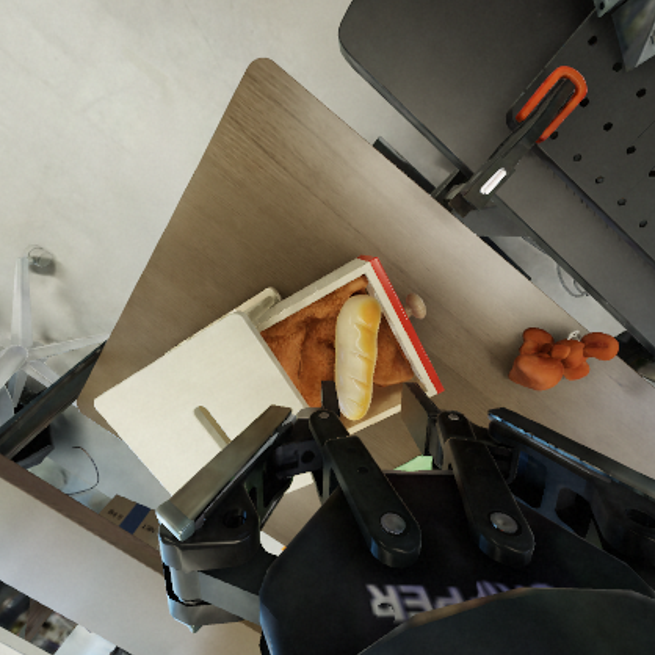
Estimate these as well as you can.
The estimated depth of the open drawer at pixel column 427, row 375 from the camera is 22.8 cm.
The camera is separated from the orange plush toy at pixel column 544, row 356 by 27.8 cm.
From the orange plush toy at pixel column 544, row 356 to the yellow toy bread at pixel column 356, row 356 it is 18.0 cm.
